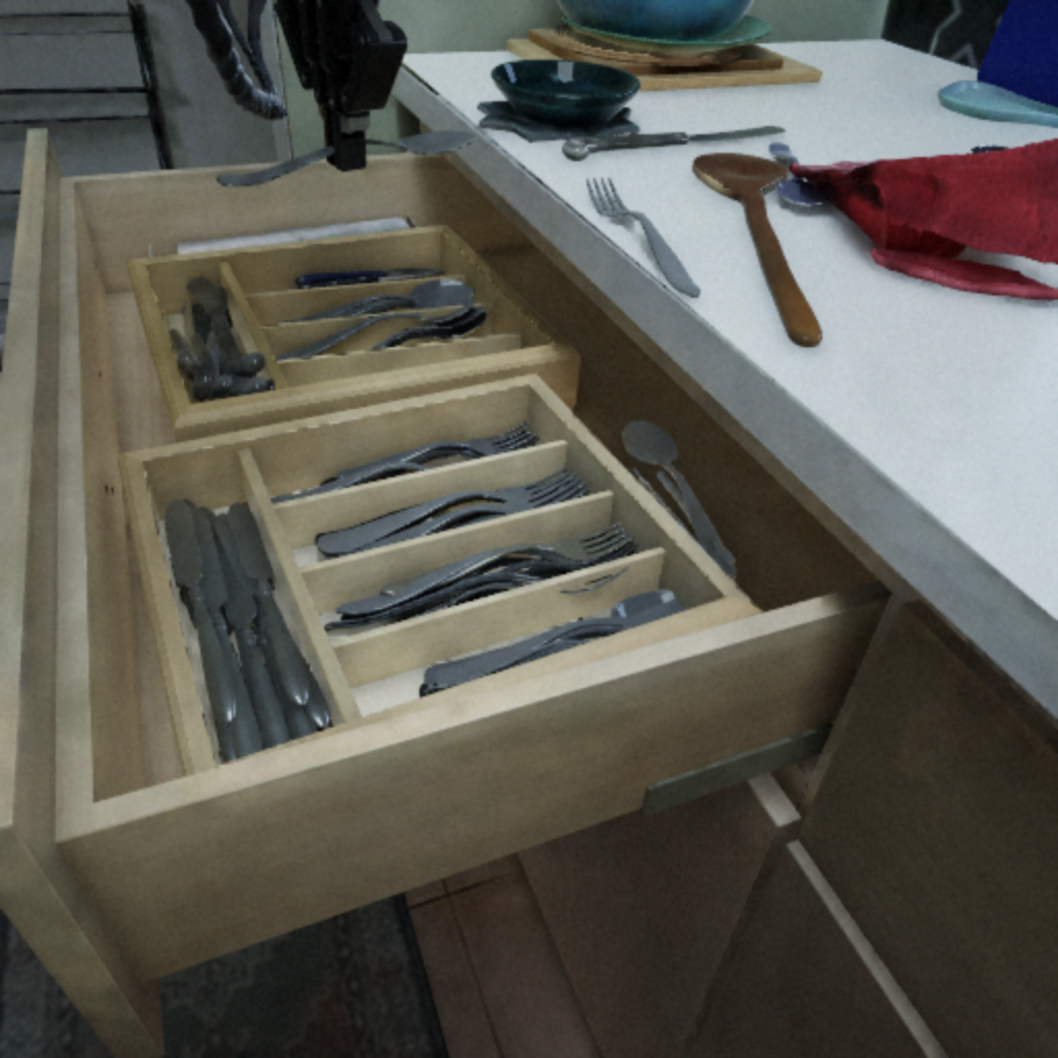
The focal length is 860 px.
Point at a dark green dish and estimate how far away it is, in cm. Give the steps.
Position in the image: (540, 87)
Endpoints: (502, 94), (635, 94)
Span in pixels = 635 - 502 = 133 px
True span: about 10.9 cm
Depth = focal length * true span / span in pixels = 860 * 10.9 / 133 = 70.5 cm
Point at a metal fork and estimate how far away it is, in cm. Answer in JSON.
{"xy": [676, 277], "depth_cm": 49.8}
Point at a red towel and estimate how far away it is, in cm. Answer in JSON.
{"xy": [1013, 195], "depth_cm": 48.5}
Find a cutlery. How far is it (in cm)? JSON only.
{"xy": [211, 575], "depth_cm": 54.1}
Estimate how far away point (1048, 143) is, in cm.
48.3
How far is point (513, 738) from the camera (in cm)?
38.8
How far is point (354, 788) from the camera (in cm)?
36.6
